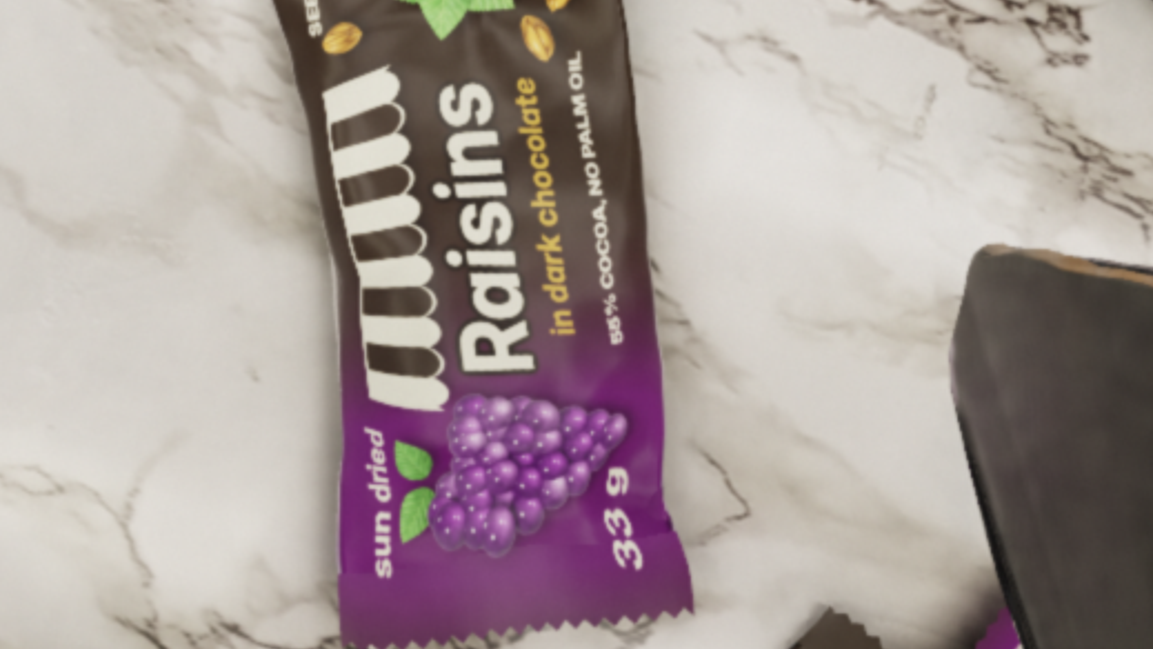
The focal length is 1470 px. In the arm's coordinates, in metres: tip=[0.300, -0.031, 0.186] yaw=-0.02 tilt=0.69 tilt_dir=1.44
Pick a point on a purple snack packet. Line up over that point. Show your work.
Purple snack packet: at (516, 392)
Spot straight below the gripper: (368, 120)
Error right in the image ≈ 0.025 m
Error up in the image ≈ -0.047 m
Image right, in the arm's axes = (cos(yaw), sin(yaw)) = (cos(-0.02), sin(-0.02)) = (1.000, -0.020)
Image up, in the arm's axes = (-sin(yaw), cos(yaw)) = (0.020, 1.000)
Move = error right * image right + error up * image up = 0.025 * (1.000, -0.020) + (-0.047) * (0.020, 1.000) = (0.024, -0.048) m
Goal = tip + move = (0.300, -0.031) + (0.024, -0.048) = (0.324, -0.079) m
Length of the move = sqrt(0.024^2 + (-0.048)^2) = 0.054 m
Lined up to begin with (within 0.02 m)? 0.054 >= 0.02, so no
